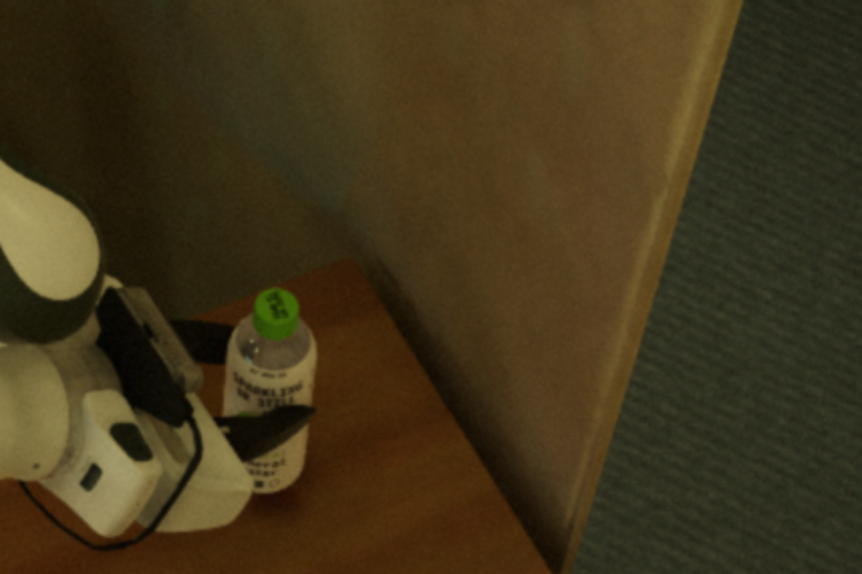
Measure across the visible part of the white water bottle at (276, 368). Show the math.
Actual size ≈ 6.0 cm
Edge pixels: (225, 364), (314, 371)
Size in pixels = √((314 - 225)² + (371 - 364)²) = 89 px
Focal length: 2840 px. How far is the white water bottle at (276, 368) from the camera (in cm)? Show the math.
Depth = focal length × actual size / size in pixels = 2840 × 6.0 / 89 = 191.5 cm
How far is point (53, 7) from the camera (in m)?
2.645
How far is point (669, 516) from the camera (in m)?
2.926
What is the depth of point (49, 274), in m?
1.678
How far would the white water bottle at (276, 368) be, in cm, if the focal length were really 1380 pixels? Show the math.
Depth = focal length × actual size / size in pixels = 1380 × 6.0 / 89 = 93.0 cm
